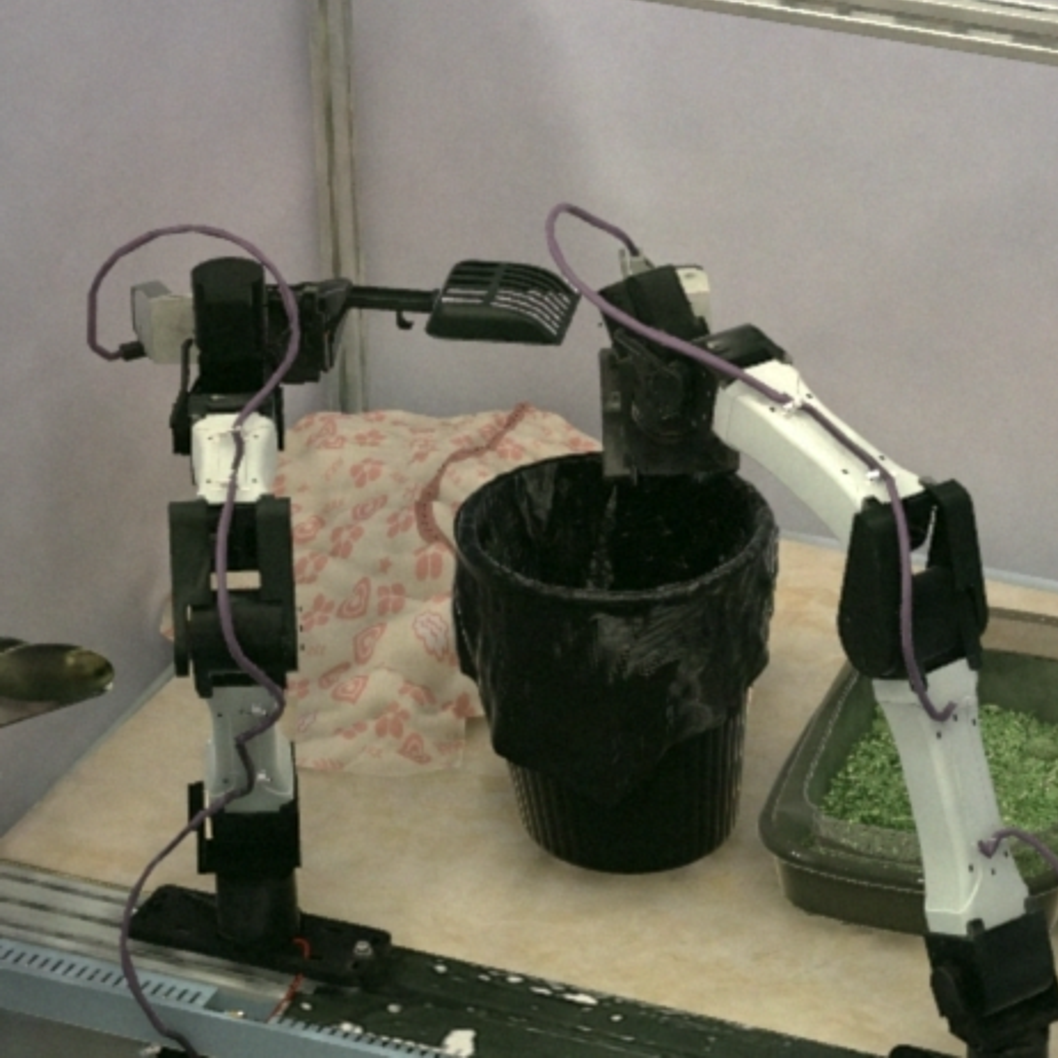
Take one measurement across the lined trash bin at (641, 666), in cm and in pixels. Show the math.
Real size ≈ 23.8 cm
Opposite edges: (453, 647), (757, 679)
Size in pixels = √((757 − 453)² + (679 − 647)²) = 306 px
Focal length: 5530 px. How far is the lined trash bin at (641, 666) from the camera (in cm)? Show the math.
Distance = focal length × real size ÷ size in pixels = 5530 × 23.8 ÷ 306 = 430.1 cm
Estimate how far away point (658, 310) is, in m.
4.100
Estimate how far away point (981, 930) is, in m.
3.963
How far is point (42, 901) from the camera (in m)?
4.334
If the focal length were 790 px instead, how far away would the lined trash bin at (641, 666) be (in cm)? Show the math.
Distance = focal length × real size ÷ size in pixels = 790 × 23.8 ÷ 306 = 61.4 cm
